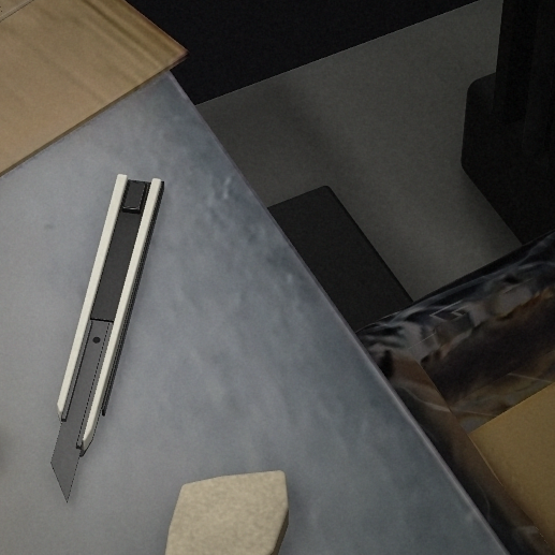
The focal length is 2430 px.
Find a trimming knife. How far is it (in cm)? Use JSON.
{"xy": [106, 305], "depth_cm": 98.0}
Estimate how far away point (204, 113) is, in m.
1.76
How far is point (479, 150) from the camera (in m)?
1.67
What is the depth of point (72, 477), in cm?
92.6
